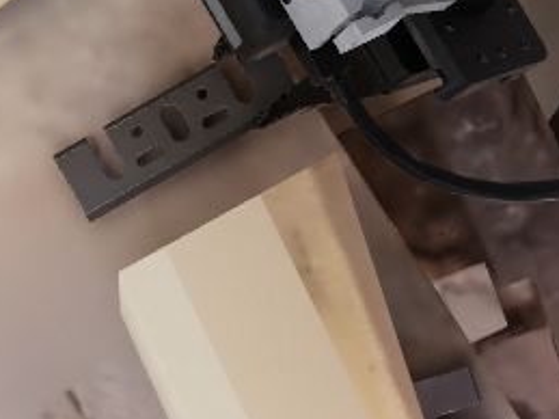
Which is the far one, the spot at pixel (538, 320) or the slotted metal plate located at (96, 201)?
Farther: the spot at pixel (538, 320)

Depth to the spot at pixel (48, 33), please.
Estimated at 920 millimeters.

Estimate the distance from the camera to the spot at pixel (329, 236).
I'd estimate 708 millimeters.

